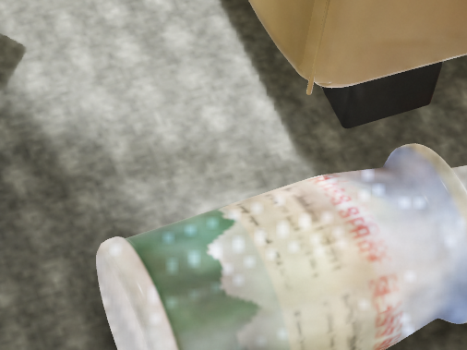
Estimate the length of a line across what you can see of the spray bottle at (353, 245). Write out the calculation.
Real size: about 7.9 cm
Edges: (330, 173), (386, 348)
Apparent size = sqrt((386 - 330)^2 + (348 - 173)^2) = 184 px
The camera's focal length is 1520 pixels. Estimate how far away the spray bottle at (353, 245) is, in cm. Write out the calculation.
Depth = focal length * real size / apparent size = 1520 * 7.9 / 184 = 65.3 cm
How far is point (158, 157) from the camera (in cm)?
73.8
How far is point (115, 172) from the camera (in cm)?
73.1
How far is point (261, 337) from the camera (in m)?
0.617
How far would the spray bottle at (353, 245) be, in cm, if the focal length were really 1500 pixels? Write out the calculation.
Depth = focal length * real size / apparent size = 1500 * 7.9 / 184 = 64.4 cm
